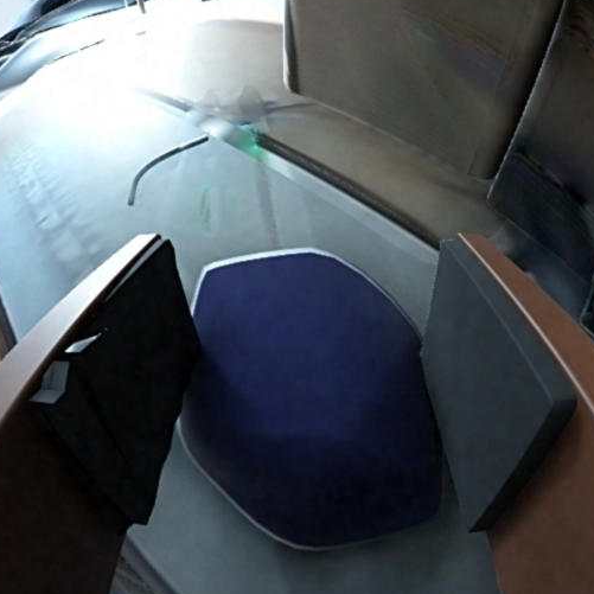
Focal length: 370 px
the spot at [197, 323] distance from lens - 73 mm.
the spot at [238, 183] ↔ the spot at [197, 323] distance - 63 mm.
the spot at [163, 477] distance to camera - 69 mm.
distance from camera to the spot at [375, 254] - 99 mm.
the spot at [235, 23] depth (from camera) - 246 mm.
